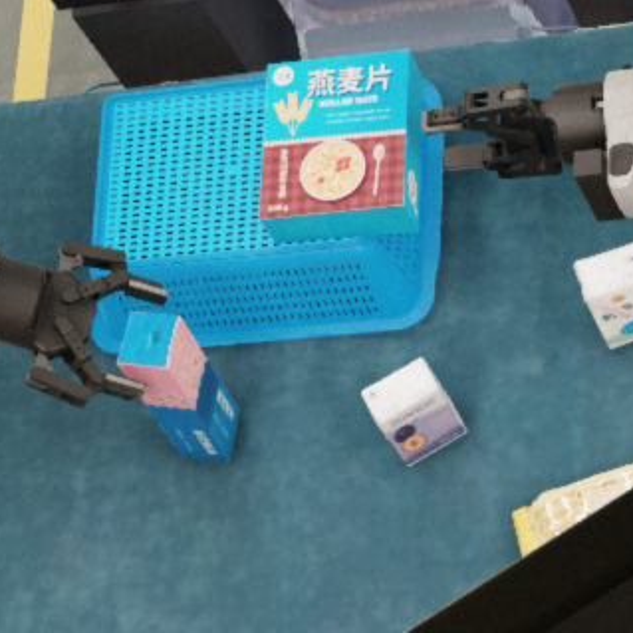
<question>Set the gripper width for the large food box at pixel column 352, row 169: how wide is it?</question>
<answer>14 centimetres</answer>
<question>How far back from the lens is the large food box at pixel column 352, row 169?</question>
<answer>287 centimetres</answer>
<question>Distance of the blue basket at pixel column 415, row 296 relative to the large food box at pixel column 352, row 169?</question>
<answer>16 centimetres</answer>
